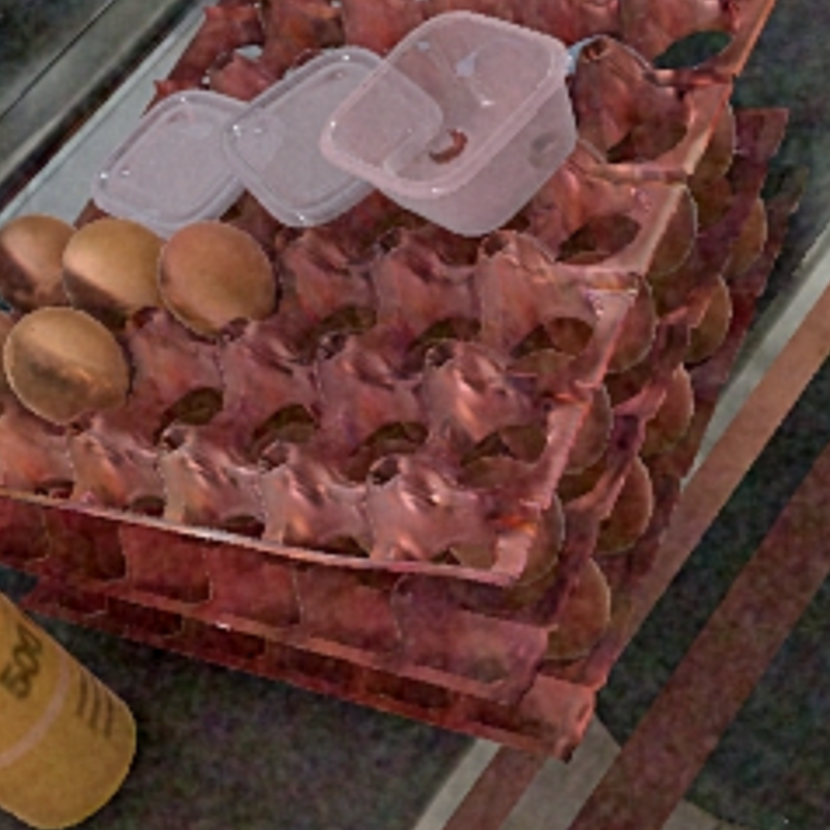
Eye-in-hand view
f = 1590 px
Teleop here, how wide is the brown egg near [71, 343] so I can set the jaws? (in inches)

1.6 inches

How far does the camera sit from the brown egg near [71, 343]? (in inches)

23.3 inches

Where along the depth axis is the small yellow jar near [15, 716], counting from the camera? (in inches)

24.3 inches

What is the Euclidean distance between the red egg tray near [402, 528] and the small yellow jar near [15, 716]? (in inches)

8.1 inches

